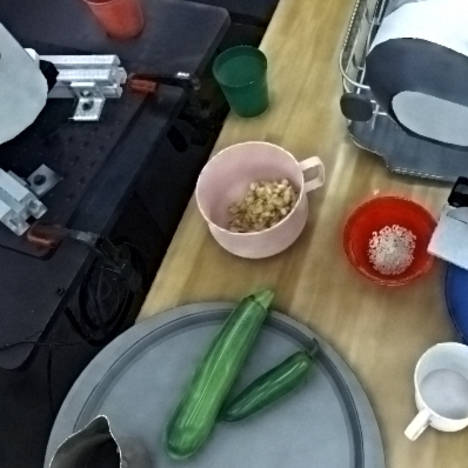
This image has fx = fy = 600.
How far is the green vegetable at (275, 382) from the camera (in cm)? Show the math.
Real size ≈ 11.4 cm
Edges: (223, 420), (313, 356)
Apparent size = √((313 − 223)² + (420 − 356)²) = 110 px
Depth = focal length × real size / apparent size = 600 × 11.4 / 110 = 62.2 cm
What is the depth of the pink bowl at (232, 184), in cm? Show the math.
Real size ≈ 14.0 cm
Edges: (239, 256), (271, 143)
Apparent size = √((271 − 239)² + (256 − 143)²) = 117 px
Depth = focal length × real size / apparent size = 600 × 14.0 / 117 = 71.8 cm
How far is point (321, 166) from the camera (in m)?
0.72
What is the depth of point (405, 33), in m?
0.35
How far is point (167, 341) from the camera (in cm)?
68.8
